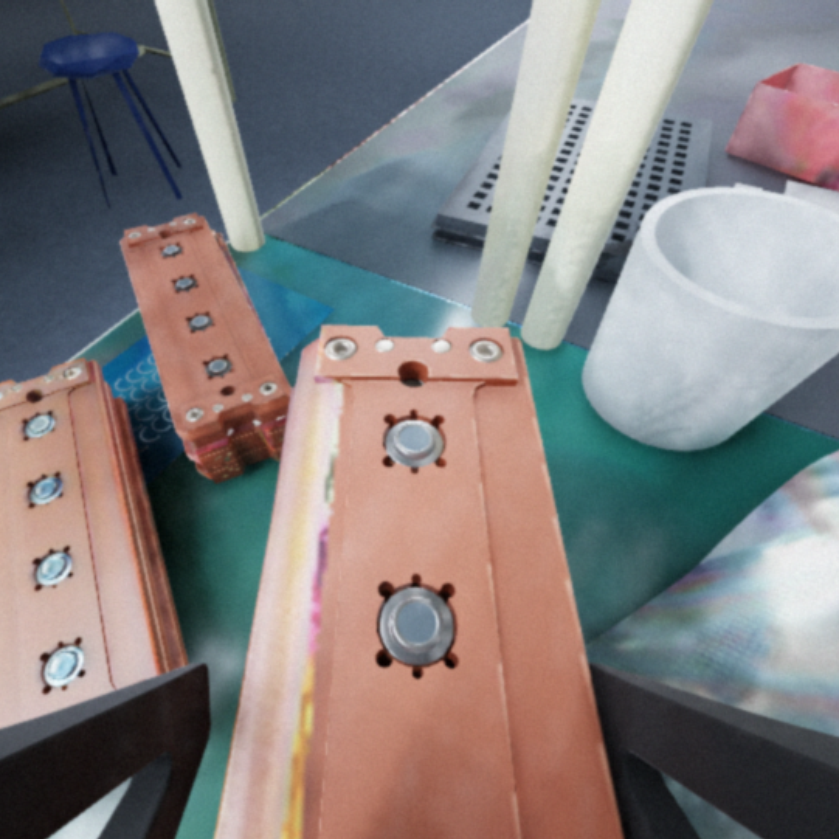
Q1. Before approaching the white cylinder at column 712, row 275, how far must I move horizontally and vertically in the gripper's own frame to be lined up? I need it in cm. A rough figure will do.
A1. right by 20 cm and up by 13 cm

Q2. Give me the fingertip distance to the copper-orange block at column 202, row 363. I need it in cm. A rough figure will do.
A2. 21 cm

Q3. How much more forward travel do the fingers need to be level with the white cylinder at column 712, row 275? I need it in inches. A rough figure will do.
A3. 8 in

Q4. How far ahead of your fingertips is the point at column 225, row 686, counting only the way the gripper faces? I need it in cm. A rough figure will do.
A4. 11 cm

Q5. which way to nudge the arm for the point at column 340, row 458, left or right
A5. left

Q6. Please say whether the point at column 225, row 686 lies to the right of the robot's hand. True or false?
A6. false

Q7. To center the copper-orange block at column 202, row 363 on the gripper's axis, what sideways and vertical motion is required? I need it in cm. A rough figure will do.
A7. left by 10 cm and up by 7 cm

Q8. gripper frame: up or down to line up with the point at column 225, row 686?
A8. down

